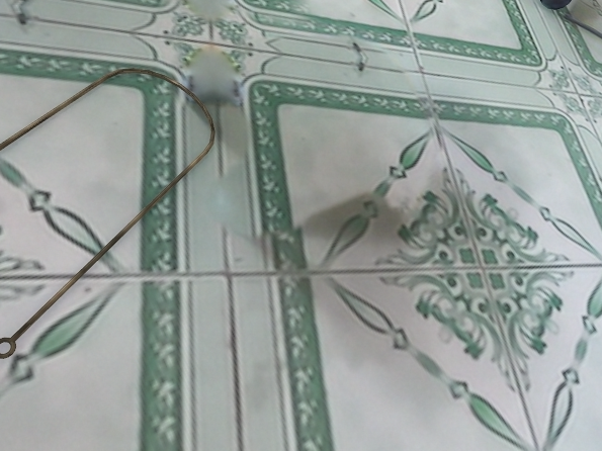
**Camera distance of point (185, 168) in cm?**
47.9

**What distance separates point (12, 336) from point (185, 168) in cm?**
21.5

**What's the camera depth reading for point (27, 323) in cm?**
37.6

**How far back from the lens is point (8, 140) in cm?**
43.5

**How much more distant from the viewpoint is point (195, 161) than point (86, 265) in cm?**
7.6

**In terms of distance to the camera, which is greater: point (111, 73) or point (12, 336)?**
point (111, 73)

